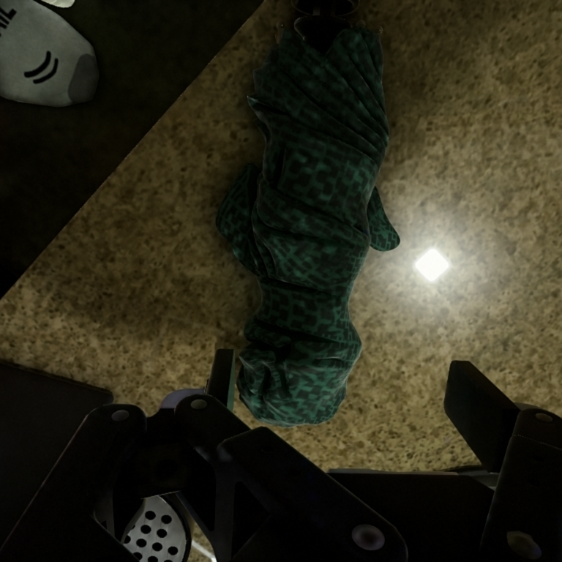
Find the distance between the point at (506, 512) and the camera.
7.6 cm
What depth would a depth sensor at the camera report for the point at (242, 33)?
23.0 cm
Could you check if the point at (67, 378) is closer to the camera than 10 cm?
no
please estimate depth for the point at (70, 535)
7.1 cm
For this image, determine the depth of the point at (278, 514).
7.7 cm
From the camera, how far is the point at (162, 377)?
28.2 cm
